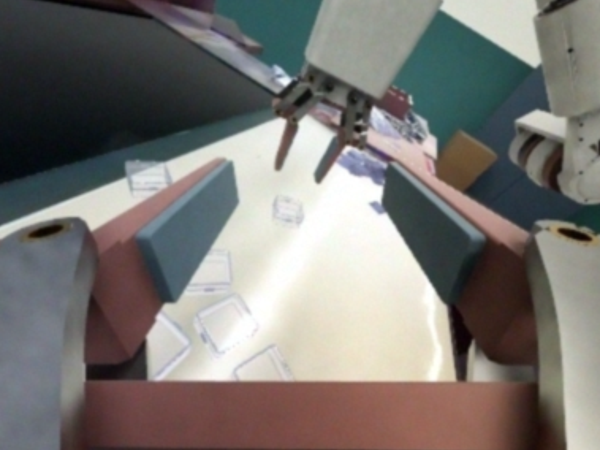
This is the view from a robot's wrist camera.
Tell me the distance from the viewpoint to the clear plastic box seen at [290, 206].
Its depth is about 12.5in.
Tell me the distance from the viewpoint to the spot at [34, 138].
Its depth is about 10.6in.
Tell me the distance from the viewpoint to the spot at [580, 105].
Its depth is about 8.2in.
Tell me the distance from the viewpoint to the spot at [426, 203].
Its depth is about 2.5in.
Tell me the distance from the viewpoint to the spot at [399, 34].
Its depth is about 7.7in.
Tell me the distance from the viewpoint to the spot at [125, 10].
Its depth is about 24.8in.
